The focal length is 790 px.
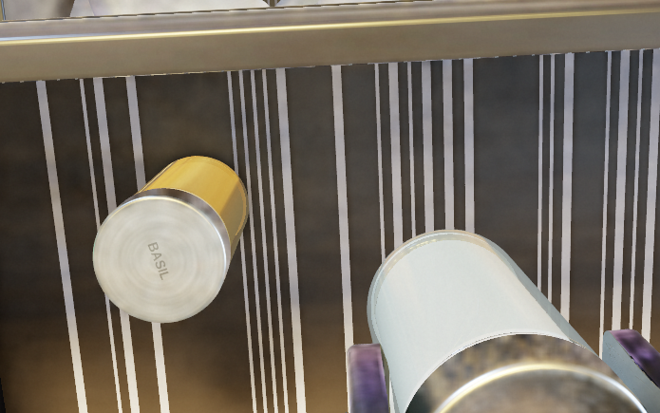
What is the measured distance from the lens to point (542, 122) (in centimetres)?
34.6

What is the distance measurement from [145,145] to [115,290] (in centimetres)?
9.8

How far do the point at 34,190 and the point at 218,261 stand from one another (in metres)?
0.130

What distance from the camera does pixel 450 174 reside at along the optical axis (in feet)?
1.150

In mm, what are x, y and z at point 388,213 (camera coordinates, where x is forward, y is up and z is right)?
(354, -3, 26)

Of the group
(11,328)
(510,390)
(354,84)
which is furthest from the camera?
(11,328)

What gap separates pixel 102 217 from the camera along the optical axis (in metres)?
0.353

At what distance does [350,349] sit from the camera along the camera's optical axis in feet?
0.517

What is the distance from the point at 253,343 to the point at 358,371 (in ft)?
0.742

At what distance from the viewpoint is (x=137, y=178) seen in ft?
1.147

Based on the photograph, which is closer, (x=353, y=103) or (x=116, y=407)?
(x=353, y=103)

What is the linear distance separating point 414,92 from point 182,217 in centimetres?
13.0

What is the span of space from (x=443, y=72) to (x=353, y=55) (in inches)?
6.70

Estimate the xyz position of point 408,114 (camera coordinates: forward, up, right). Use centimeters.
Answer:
(34.4, 4.0, 3.4)

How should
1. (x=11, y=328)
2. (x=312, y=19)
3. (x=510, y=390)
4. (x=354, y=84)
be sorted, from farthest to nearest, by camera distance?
(x=11, y=328) → (x=354, y=84) → (x=312, y=19) → (x=510, y=390)

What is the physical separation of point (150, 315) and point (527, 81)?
0.187 m

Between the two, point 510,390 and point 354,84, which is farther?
point 354,84

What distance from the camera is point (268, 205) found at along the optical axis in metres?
0.353

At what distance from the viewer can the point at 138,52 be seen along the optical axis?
0.177 m

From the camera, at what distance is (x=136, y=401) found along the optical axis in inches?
14.68

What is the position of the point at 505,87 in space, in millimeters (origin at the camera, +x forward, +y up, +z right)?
(342, 51, 76)

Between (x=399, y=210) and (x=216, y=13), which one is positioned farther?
(x=399, y=210)

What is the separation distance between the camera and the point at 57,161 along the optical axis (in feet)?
1.141
